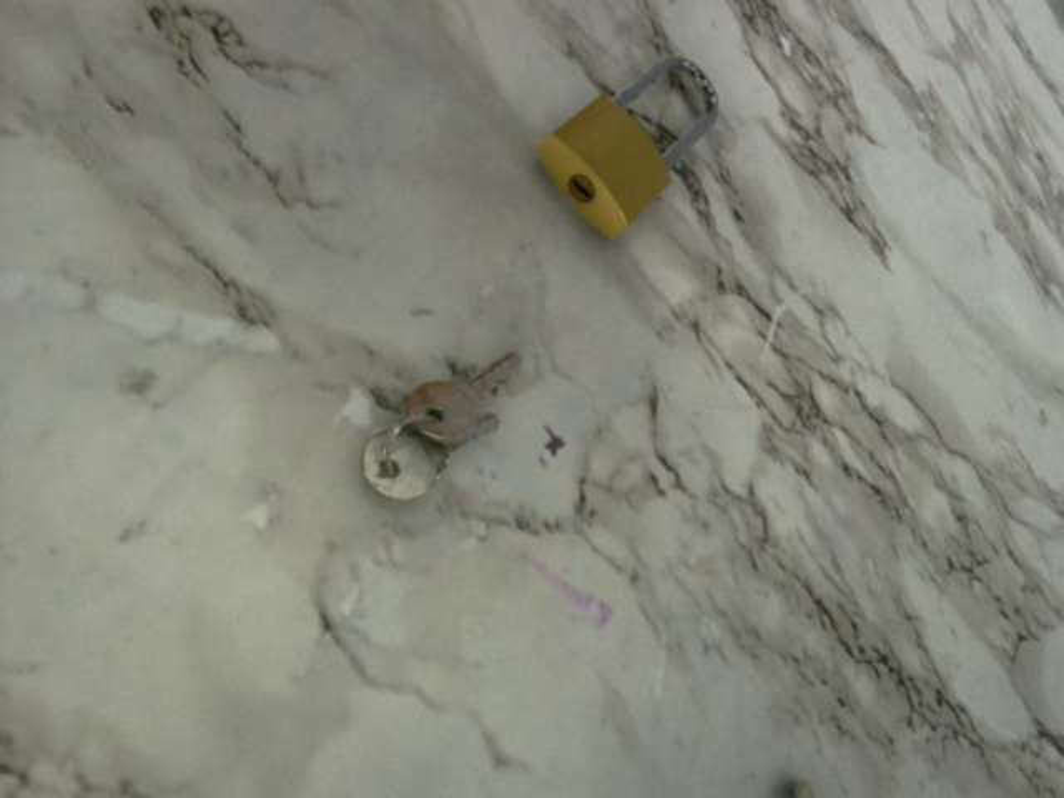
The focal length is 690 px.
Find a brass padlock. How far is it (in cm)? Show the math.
Pixel: (634, 170)
Endpoints: (596, 97), (669, 170)
Size in pixels = sqrt((669 - 596)**2 + (170 - 97)**2) = 103 px
Actual size ~ 2.9 cm
Distance = focal length * actual size / size in pixels = 690 * 2.9 / 103 = 19.4 cm
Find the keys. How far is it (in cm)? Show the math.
Pixel: (416, 453)
Endpoints: (415, 388), (465, 445)
Size in pixels = sqrt((465 - 415)**2 + (445 - 388)**2) = 76 px
Actual size ~ 1.6 cm
Distance = focal length * actual size / size in pixels = 690 * 1.6 / 76 = 14.5 cm
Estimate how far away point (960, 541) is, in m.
0.237
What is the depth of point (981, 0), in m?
0.379
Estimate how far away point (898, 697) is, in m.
0.200
